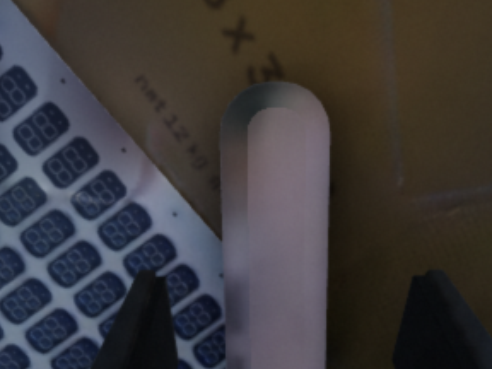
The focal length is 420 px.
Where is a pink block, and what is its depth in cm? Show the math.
Pixel: (274, 219)
Edge pixels: (222, 249), (328, 249)
Span in the image = 328 − 222 = 106 px
Physical span ≈ 2.9 cm
Depth = focal length × physical span / span in the image = 420 × 2.9 / 106 = 11.5 cm
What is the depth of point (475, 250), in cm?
14.1
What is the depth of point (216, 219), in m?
0.14
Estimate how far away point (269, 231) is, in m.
0.11
